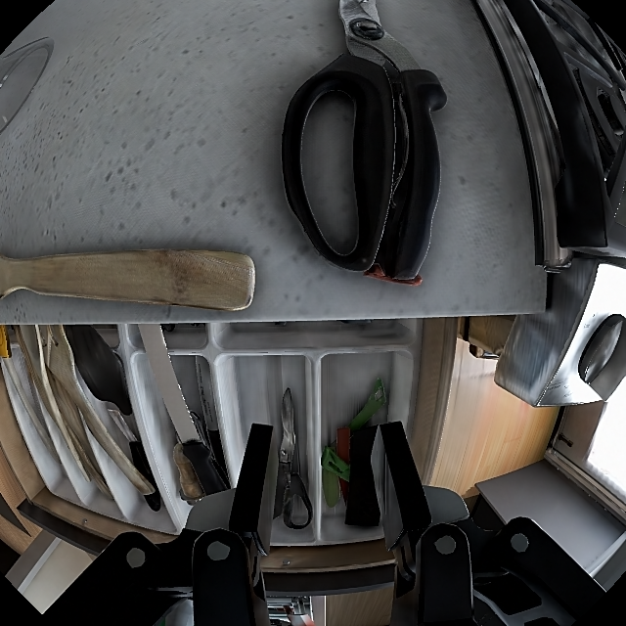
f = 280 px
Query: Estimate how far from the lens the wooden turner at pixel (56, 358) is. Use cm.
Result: approx. 21.7 cm
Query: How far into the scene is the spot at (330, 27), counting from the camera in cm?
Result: approx. 9.8 cm
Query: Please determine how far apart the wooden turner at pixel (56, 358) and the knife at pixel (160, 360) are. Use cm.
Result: approx. 14.6 cm
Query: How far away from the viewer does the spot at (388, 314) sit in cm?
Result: approx. 12.3 cm
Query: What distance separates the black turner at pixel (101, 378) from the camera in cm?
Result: approx. 23.5 cm
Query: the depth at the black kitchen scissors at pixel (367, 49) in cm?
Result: approx. 9.5 cm
